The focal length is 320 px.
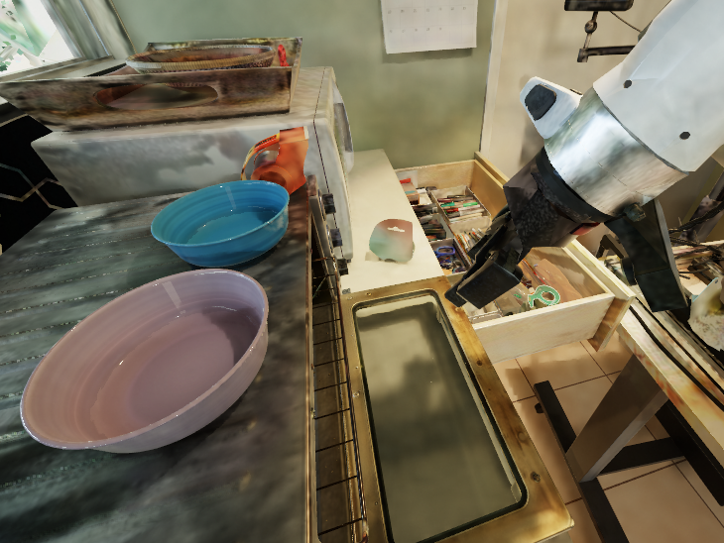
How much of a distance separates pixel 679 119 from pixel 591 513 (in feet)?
4.189

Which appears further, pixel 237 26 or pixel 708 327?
pixel 237 26

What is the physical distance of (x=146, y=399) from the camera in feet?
0.756

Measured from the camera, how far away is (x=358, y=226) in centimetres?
79.0

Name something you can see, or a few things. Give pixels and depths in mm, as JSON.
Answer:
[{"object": "blue bowl", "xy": [250, 207], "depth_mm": 379}, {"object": "oven rack", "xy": [364, 532], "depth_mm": 236}, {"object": "orange-red tape dispenser", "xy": [271, 164], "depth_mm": 379}, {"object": "pink bowl", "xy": [132, 347], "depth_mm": 255}, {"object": "brown tray", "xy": [82, 97], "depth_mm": 480}]

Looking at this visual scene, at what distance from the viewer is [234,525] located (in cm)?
17.7

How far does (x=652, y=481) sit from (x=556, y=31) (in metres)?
1.635

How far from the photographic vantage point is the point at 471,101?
103.9cm

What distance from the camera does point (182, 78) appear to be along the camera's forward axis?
0.461 metres

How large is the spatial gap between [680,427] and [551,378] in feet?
1.509

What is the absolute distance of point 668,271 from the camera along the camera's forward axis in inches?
6.70

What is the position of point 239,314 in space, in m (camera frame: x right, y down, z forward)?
(-0.083, 0.027, 0.263)

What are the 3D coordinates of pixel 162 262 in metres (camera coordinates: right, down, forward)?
(-0.178, -0.016, 0.346)

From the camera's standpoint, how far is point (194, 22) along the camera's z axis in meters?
0.884

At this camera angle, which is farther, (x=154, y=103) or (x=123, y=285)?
(x=154, y=103)

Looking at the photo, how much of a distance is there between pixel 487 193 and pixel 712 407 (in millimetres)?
829

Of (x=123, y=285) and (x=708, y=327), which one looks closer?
(x=123, y=285)

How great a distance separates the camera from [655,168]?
151 millimetres
